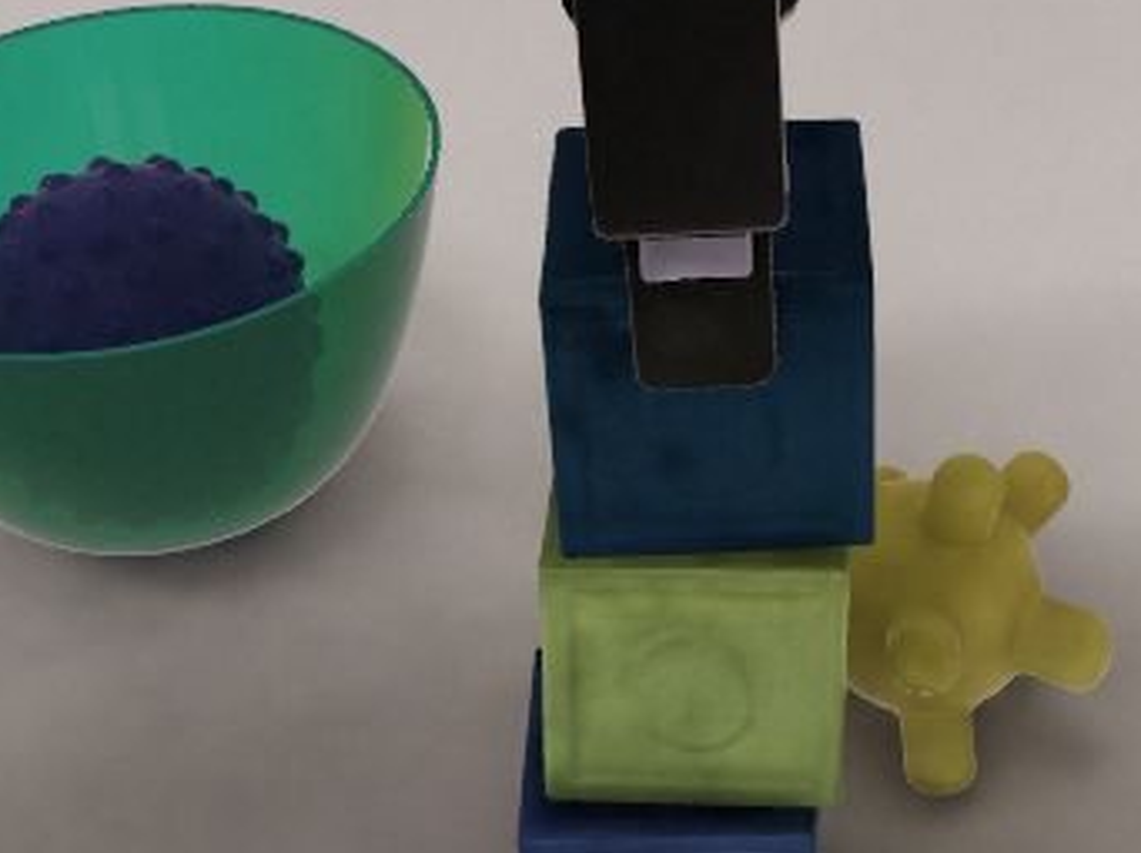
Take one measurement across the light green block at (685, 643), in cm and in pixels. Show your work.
Physical size ≈ 5.3 cm
Edges: (542, 639), (846, 649)
Apparent size = √((846 − 542)² + (649 − 639)²) = 304 px
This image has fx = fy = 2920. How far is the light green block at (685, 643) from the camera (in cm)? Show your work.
Distance = focal length × physical size ÷ apparent size = 2920 × 5.3 ÷ 304 = 50.9 cm
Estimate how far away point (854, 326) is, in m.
0.471
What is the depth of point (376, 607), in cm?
66.7
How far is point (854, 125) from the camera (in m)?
0.508
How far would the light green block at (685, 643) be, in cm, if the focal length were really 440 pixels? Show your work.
Distance = focal length × physical size ÷ apparent size = 440 × 5.3 ÷ 304 = 7.7 cm
